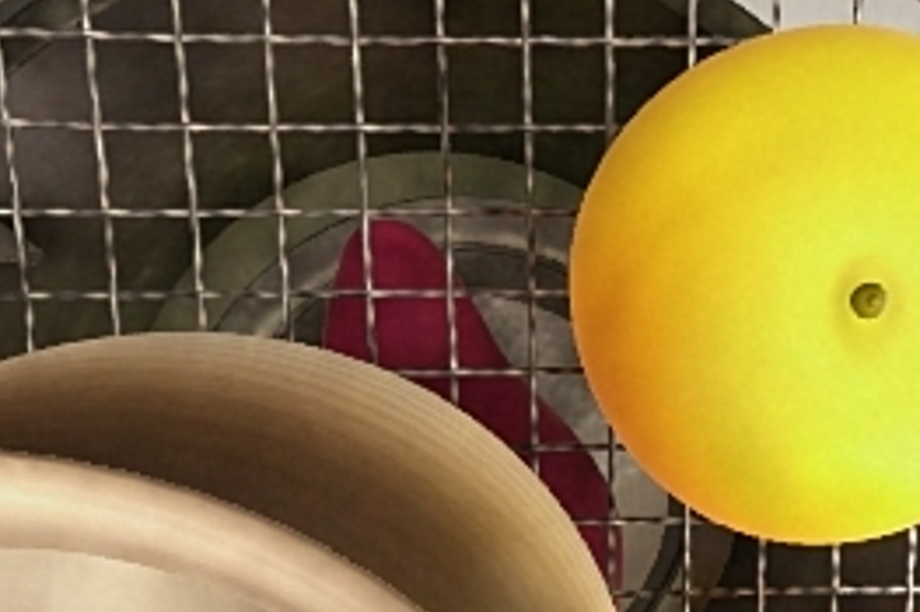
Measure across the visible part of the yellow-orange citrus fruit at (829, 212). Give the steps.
True size ~ 6.8 cm
Endpoints: (829, 24), (829, 541)
Apparent size = 541 - 24 = 517 px
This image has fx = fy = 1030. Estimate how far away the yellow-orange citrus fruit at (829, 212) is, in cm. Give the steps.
Distance = focal length * true size / apparent size = 1030 * 6.8 / 517 = 13.5 cm
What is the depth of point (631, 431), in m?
0.146
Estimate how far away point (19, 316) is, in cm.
22.4
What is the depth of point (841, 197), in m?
0.125
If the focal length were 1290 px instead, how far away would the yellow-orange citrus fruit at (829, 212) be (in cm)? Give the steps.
Distance = focal length * true size / apparent size = 1290 * 6.8 / 517 = 17.0 cm
